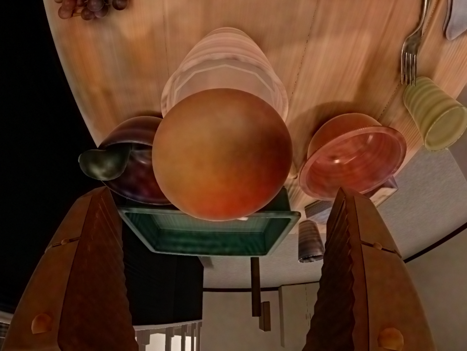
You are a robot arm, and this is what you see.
Edge to edge, the orange round fruit near 236,156 spans 0.067 m.
The distance from the camera to the orange round fruit near 236,156 comes out to 0.087 m.
In the real scene, the dark cup near 313,243 and the orange round fruit near 236,156 are separated by 0.495 m, point to point.
In camera coordinates, the dark cup near 313,243 has a depth of 0.505 m.
